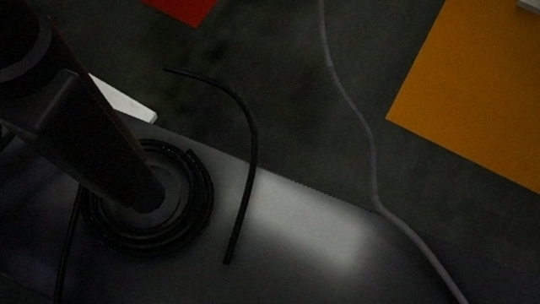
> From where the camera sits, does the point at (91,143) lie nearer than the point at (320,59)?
Yes.
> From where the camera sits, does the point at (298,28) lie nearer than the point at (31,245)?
No.
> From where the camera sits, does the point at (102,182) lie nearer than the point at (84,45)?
Yes.
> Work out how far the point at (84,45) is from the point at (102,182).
121.0 cm
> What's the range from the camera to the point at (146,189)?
27.2 cm or so.
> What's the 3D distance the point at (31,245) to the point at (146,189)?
Roughly 10.5 cm.
